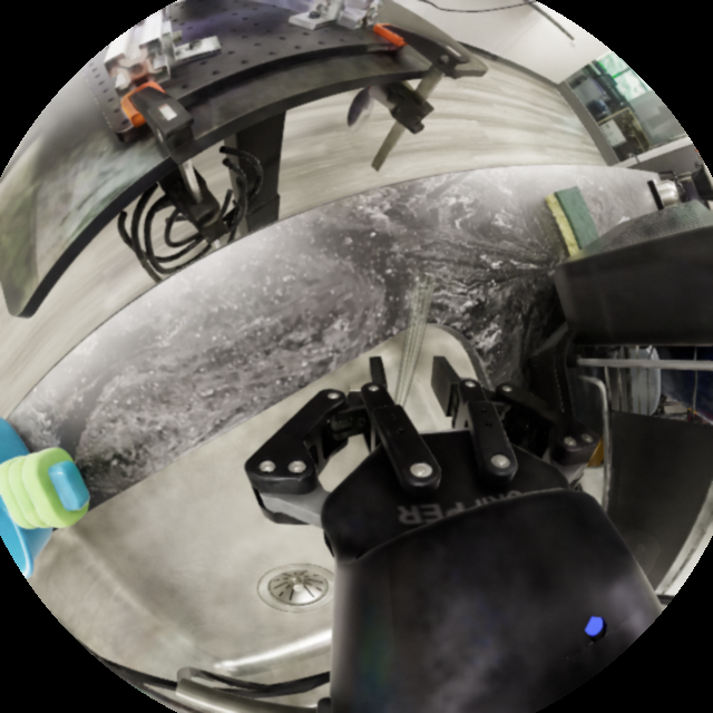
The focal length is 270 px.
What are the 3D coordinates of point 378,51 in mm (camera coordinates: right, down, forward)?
(22, -311, 155)

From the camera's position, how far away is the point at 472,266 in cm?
16.7

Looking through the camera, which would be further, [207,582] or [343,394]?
[207,582]

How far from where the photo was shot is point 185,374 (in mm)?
118

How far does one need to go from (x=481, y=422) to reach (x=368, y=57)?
321mm

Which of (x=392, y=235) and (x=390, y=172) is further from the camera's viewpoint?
(x=390, y=172)

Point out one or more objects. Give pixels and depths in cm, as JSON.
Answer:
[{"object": "sink strainer basket", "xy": [299, 586], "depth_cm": 28.4}, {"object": "clear straw", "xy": [419, 303], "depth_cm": 12.2}]

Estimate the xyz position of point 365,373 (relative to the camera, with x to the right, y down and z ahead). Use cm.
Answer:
(1.0, 1.9, 29.7)

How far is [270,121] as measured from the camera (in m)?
0.229

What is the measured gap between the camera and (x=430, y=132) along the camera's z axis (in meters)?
1.167

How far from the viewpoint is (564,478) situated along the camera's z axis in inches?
2.64

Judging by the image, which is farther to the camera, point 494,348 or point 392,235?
point 494,348

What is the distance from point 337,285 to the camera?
140 millimetres

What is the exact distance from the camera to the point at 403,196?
15.1 cm

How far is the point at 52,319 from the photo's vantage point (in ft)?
2.140

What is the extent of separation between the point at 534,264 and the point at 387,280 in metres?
0.142

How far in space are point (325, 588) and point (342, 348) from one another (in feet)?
1.230

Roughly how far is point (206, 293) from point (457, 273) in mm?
147
